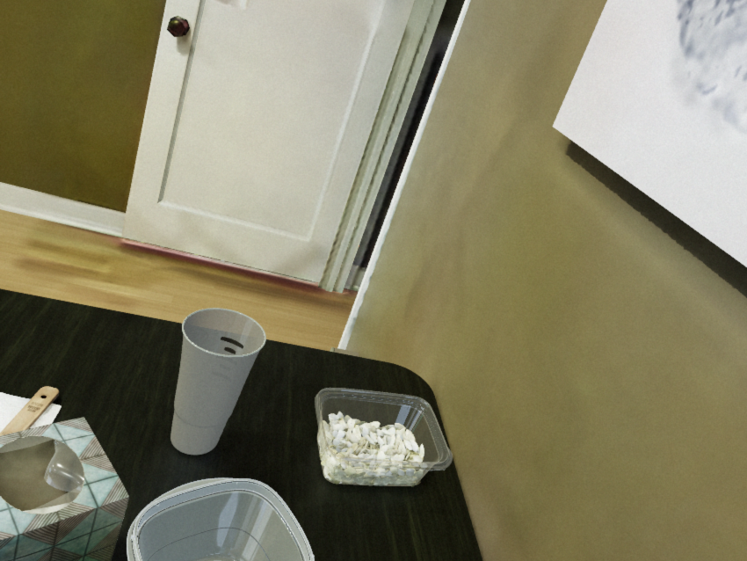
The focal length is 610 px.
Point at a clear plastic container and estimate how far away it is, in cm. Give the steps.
Pixel: (348, 403)
Edge pixels: (381, 485), (384, 392)
Size in the image = √((384 − 381)² + (485 − 392)²) = 93 px
Real size ≈ 13.6 cm
Depth = focal length × real size / size in the image = 610 × 13.6 / 93 = 89.2 cm
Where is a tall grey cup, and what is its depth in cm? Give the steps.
Pixel: (205, 416)
Edge pixels: (171, 443), (234, 310)
Size in the image = √((234 − 171)² + (443 − 310)²) = 147 px
Real size ≈ 18.3 cm
Depth = focal length × real size / size in the image = 610 × 18.3 / 147 = 75.9 cm
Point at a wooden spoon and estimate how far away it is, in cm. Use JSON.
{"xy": [34, 409], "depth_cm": 73.5}
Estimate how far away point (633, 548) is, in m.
0.563
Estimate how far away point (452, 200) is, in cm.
128.7
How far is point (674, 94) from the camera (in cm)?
61.2
